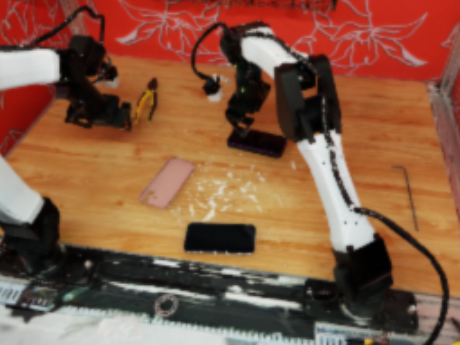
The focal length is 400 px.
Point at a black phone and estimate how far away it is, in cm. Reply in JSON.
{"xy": [275, 141], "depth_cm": 104.5}
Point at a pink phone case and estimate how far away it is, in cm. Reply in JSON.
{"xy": [177, 167], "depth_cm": 100.1}
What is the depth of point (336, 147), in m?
0.648
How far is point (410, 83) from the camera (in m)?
1.262
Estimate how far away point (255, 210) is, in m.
0.907
